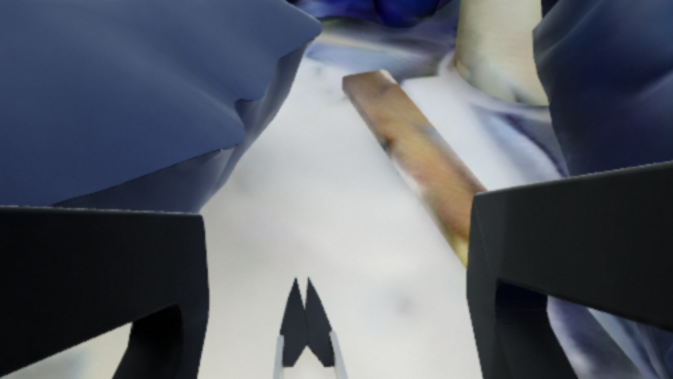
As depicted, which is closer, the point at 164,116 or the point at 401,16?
the point at 164,116

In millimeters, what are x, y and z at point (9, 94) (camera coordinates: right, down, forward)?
(-71, -21, 140)

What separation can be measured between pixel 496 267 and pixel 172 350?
0.120 feet

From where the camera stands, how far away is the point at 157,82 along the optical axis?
0.15 m

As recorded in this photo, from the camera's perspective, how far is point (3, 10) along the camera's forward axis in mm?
149

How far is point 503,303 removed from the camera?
70 mm

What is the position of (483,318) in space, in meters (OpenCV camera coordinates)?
(0.017, 0.015, 0.076)

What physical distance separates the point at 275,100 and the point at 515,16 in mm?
159

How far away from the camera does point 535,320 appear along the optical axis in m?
0.07

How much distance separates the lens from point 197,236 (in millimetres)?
80

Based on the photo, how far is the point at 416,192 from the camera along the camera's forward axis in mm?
277

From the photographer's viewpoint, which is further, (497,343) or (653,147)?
(653,147)

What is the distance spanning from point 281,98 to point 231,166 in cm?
3.2

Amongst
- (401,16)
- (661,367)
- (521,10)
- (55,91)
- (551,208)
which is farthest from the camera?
(401,16)

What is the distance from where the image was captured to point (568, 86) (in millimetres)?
166

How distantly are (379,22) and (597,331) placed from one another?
26.3 cm

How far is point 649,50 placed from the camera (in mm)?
148
